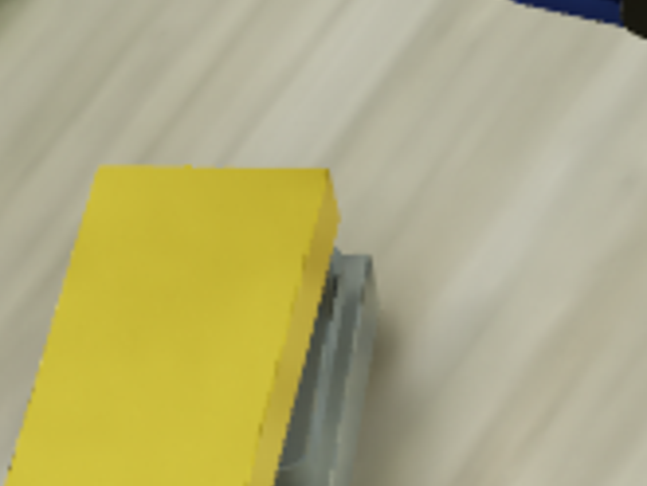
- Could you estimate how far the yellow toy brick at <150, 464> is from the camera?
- 34.6 inches
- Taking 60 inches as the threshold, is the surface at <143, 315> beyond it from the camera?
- no
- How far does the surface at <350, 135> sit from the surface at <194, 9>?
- 1.5 inches
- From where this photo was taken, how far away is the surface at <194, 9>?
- 38.8 inches
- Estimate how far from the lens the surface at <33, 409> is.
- 35.0 inches
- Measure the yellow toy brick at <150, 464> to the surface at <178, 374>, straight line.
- 0.6 inches
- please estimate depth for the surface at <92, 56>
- 38.7 inches
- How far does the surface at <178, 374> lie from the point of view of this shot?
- 35.0 inches
